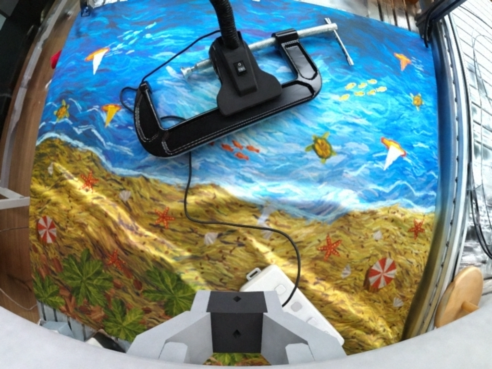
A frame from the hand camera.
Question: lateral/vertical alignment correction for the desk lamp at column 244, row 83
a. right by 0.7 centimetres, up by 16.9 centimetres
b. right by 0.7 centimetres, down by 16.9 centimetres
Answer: a. right by 0.7 centimetres, up by 16.9 centimetres

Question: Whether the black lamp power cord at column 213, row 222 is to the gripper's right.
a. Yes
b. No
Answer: b. No

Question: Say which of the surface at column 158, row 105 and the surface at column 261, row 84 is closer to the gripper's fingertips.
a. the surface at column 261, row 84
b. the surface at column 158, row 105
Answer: a. the surface at column 261, row 84

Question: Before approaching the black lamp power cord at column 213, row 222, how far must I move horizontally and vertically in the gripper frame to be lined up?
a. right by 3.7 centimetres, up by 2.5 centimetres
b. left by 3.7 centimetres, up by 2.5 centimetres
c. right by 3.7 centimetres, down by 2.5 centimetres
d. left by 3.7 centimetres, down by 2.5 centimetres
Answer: d. left by 3.7 centimetres, down by 2.5 centimetres

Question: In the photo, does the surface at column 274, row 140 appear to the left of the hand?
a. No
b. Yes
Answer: a. No

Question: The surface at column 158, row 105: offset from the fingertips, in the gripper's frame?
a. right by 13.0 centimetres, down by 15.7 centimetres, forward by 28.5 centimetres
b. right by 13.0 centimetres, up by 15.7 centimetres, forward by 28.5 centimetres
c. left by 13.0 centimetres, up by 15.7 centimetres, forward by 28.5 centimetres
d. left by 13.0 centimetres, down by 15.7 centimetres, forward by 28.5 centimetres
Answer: c. left by 13.0 centimetres, up by 15.7 centimetres, forward by 28.5 centimetres

